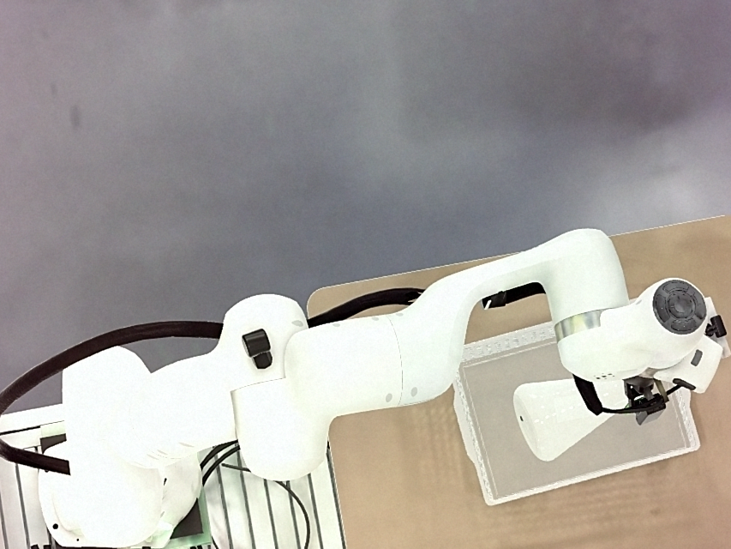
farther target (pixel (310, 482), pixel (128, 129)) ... pixel (128, 129)
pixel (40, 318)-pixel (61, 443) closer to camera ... pixel (61, 443)
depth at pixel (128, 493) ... 4.02 m
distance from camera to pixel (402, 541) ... 4.24 m
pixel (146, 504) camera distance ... 4.03 m
